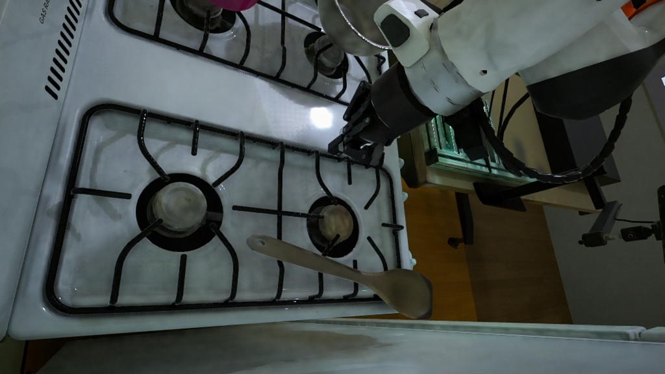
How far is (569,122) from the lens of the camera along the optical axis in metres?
1.34

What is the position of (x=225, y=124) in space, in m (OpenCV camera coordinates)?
(-0.148, -0.086, 0.471)

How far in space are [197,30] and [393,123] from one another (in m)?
0.34

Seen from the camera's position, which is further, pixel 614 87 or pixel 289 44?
pixel 289 44

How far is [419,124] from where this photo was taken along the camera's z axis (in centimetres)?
38.3

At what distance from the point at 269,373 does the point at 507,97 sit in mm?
1297

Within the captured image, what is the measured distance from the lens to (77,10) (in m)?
0.38

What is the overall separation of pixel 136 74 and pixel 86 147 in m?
0.11

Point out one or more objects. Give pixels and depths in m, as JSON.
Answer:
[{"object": "stove grate", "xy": [143, 113], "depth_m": 0.388}, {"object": "wooden spoon", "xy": [408, 291], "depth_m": 0.526}]

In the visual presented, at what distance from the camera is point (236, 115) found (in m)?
0.48

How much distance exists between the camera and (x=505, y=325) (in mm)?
608

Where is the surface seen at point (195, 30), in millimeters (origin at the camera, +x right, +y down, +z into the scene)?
(-205, -235, 513)

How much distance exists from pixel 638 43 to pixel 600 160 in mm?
124

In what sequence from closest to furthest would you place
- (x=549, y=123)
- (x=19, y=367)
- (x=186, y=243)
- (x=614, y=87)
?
(x=614, y=87) → (x=186, y=243) → (x=19, y=367) → (x=549, y=123)

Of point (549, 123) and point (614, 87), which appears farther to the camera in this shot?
point (549, 123)

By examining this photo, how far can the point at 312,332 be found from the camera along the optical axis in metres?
0.79

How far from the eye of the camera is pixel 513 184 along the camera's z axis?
113.4 centimetres

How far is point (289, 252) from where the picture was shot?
16.87 inches
